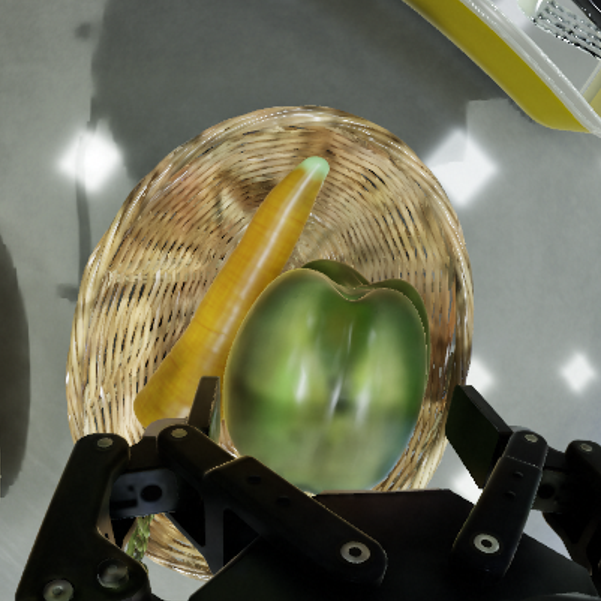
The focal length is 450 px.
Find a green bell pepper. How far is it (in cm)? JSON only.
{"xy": [294, 364], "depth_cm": 14.0}
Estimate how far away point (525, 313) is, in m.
0.223
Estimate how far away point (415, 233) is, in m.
0.164
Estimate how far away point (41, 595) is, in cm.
6.1
